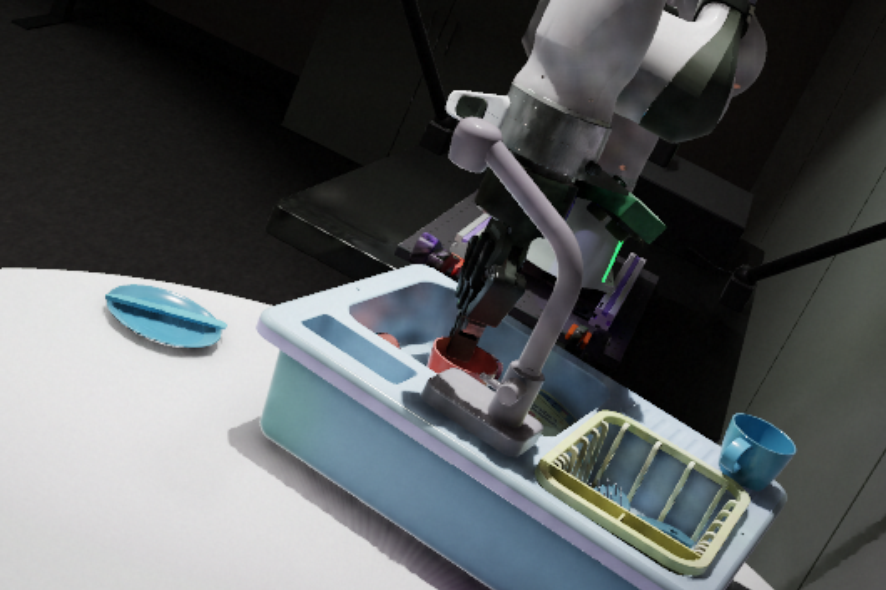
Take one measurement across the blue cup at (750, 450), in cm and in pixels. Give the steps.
Actual span ~ 5.3 cm
Edge pixels: (725, 433), (780, 471)
Apparent span = sqrt((780 - 725)**2 + (471 - 433)**2) = 67 px
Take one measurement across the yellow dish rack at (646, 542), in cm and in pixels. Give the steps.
Actual span ~ 14.0 cm
Edge pixels: (566, 438), (724, 541)
Apparent span = sqrt((724 - 566)**2 + (541 - 438)**2) = 189 px
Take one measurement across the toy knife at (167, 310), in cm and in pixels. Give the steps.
Actual span ~ 10.3 cm
Edge pixels: (105, 294), (227, 326)
Apparent span = sqrt((227 - 105)**2 + (326 - 294)**2) = 126 px
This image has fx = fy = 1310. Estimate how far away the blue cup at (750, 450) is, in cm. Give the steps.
Distance = focal length * actual span / apparent span = 1310 * 5.3 / 67 = 103.6 cm
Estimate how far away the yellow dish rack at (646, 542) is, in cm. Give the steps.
Distance = focal length * actual span / apparent span = 1310 * 14.0 / 189 = 97.0 cm
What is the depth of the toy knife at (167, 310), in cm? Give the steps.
Distance = focal length * actual span / apparent span = 1310 * 10.3 / 126 = 107.1 cm
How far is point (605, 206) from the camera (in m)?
1.06
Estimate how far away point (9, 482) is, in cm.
82.8
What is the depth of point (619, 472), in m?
1.08
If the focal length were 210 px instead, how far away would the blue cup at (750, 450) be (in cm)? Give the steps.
Distance = focal length * actual span / apparent span = 210 * 5.3 / 67 = 16.6 cm
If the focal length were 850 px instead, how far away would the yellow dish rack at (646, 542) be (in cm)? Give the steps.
Distance = focal length * actual span / apparent span = 850 * 14.0 / 189 = 63.0 cm
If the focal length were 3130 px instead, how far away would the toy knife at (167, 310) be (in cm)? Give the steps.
Distance = focal length * actual span / apparent span = 3130 * 10.3 / 126 = 255.9 cm
